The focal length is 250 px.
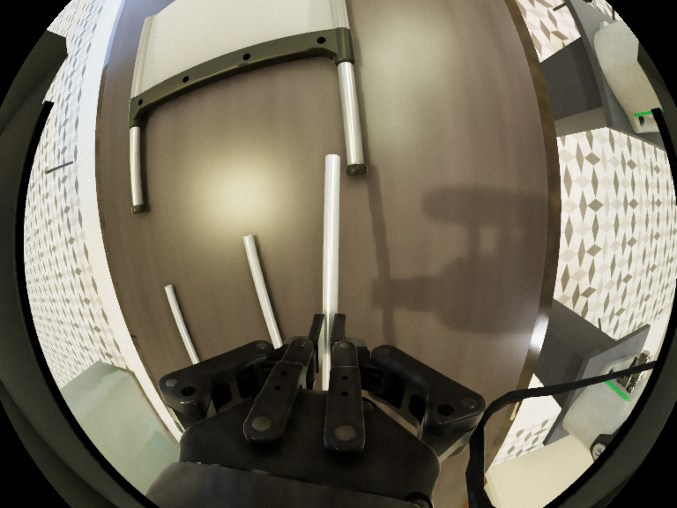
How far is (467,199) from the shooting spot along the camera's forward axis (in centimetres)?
20.8

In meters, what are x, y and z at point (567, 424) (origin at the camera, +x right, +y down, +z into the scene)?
(0.410, 0.306, 0.246)

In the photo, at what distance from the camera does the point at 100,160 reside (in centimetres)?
23.0

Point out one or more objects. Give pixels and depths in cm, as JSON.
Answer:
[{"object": "long straight rod", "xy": [333, 279], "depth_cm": 15.8}]

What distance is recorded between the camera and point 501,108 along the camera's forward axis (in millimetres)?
183

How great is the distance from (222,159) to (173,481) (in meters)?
0.249

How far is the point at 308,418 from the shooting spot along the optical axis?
0.073m

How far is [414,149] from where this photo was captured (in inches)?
7.98

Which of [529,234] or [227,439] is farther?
[529,234]

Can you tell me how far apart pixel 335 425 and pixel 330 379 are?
24 mm

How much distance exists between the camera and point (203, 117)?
0.210 metres

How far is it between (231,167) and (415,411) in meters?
0.241

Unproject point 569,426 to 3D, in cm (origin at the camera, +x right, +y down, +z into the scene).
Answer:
(41.1, 30.7, 24.0)

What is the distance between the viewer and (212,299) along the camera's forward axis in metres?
0.254

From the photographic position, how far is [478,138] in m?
0.194

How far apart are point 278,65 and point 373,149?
127 mm

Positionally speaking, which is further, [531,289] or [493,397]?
[493,397]

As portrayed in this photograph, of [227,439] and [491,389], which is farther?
[491,389]
